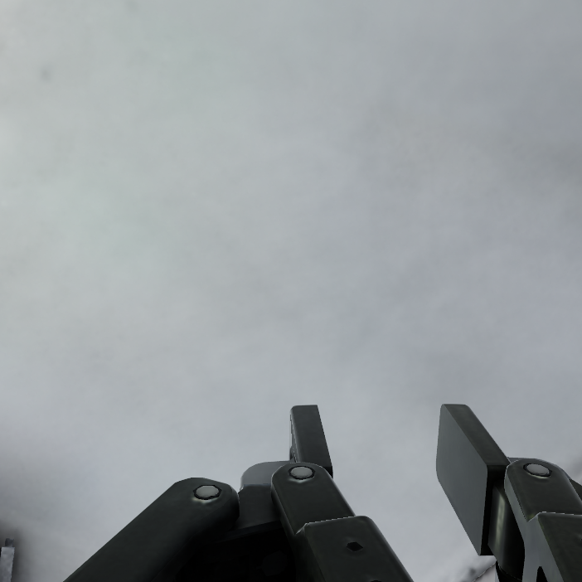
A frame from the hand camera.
how far away is the spot at pixel (x=554, y=568) from the camera in this shot
Use a full sentence. The spot at pixel (x=554, y=568) has a depth from the camera of 8.9 cm.
Give me the range from the camera to the spot at pixel (x=480, y=487). Use a full sentence. The spot at pixel (x=480, y=487) lies at roughly 13.4 cm from the camera.
The spot at pixel (x=285, y=565) and the spot at pixel (x=453, y=414): how much farther off is the second one? Use a full sentence. Measured from the camera, the spot at pixel (x=453, y=414) sits behind the spot at pixel (x=285, y=565) by 4.1 cm.
Could you estimate how far the spot at pixel (x=318, y=511) is from the camera? Use a full sentence. In this image, the depth of the spot at pixel (x=318, y=511) is roughly 10.7 cm.
What distance separates the spot at pixel (x=283, y=535) from the camera? Use a full sentence. The picture puts the spot at pixel (x=283, y=535) at a depth of 11.4 cm.
Tell me the distance from the viewpoint to the spot at pixel (x=192, y=575). Use a full sentence. The spot at pixel (x=192, y=575) has a depth from the camera of 11.0 cm.
